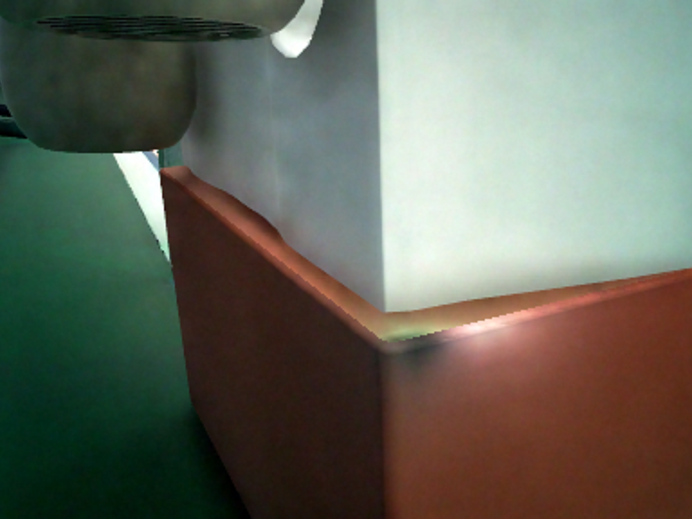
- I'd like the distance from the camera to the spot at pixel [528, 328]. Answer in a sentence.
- The depth is 0.153 metres.
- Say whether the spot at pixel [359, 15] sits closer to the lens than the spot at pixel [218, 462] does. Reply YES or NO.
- YES.
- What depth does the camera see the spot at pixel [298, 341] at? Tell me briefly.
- Depth: 0.188 metres.
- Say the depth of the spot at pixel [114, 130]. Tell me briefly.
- Approximately 0.265 metres.
